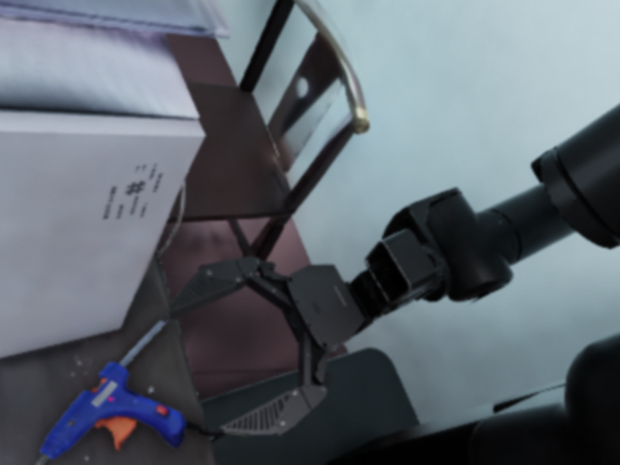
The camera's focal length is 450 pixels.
Prompt: At what distance from the camera does the narrow white box seen at 11,132 appear? Use centimetres.
Response: Roughly 22.2 cm from the viewpoint.

Prompt: At what distance from the camera does the blue hot glue gun seen at 105,407 appear? Use centimetres.
Response: Roughly 45.2 cm from the viewpoint.

Prompt: At what distance from the camera does the wooden chair seen at 219,167 appear? Use centimetres.
Response: Roughly 115.8 cm from the viewpoint.

Prompt: At what distance from the camera does the point at 213,18 appear? Use centimetres.
Response: Roughly 32.8 cm from the viewpoint.

Prompt: At what distance from the camera does the point at 271,322 appear? Use centimetres.
Response: Roughly 146.8 cm from the viewpoint.

